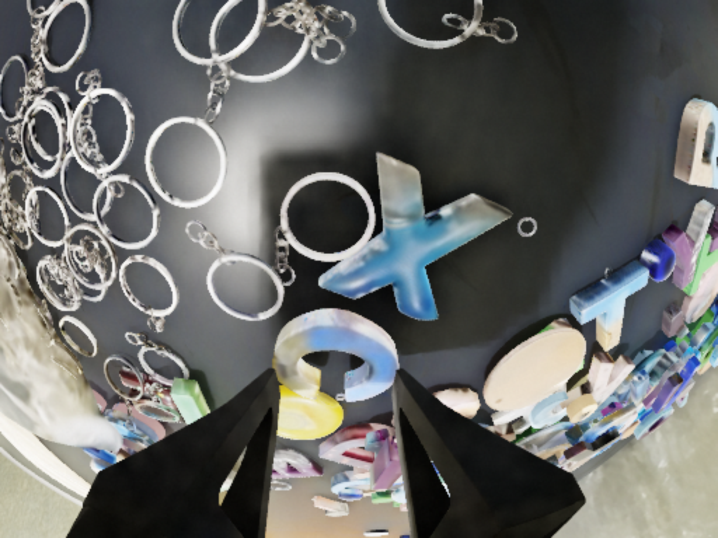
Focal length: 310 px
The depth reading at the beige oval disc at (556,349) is 117mm.
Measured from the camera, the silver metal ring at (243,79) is 66mm away.
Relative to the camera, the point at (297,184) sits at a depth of 83mm.
